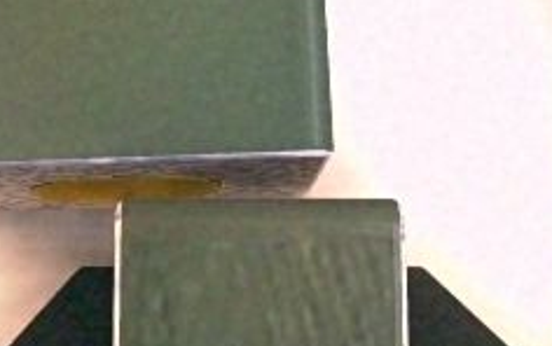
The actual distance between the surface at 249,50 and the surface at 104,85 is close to 1.2 cm.
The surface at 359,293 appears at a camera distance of 7.7 cm.
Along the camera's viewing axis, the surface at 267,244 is 7.7 cm out.
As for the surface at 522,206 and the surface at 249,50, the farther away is the surface at 522,206.
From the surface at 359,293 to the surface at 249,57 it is 2.3 cm.
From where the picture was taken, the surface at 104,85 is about 8.8 cm away.
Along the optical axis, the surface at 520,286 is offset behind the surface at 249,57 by 3.5 cm.
